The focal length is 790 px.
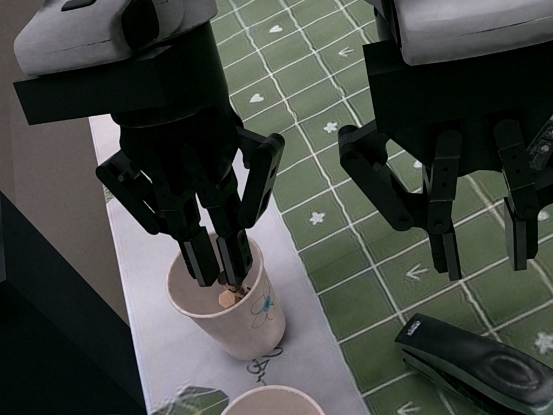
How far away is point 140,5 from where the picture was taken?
1.339 feet

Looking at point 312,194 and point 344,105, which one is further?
point 344,105

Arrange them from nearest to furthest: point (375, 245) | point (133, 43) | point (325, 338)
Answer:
1. point (133, 43)
2. point (325, 338)
3. point (375, 245)

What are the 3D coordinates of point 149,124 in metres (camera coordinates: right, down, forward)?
(-0.075, -0.049, 0.460)

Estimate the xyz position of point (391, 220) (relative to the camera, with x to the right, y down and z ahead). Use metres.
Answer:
(0.059, 0.007, 0.406)

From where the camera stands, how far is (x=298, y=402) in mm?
472

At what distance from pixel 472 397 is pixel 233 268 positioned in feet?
0.573

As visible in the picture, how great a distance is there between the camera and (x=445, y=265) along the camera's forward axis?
43.1 cm

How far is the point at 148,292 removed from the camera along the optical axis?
67.4 cm

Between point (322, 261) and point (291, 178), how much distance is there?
0.105 metres

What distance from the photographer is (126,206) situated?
1.725ft

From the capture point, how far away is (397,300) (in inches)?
22.69

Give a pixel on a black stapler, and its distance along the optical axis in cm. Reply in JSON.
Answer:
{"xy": [464, 361], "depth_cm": 46.9}

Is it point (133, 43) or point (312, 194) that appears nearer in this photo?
point (133, 43)

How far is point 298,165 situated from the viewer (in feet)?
2.315

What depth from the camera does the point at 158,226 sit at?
524 millimetres

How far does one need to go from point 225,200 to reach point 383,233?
167mm

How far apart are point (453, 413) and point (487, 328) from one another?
2.55 inches
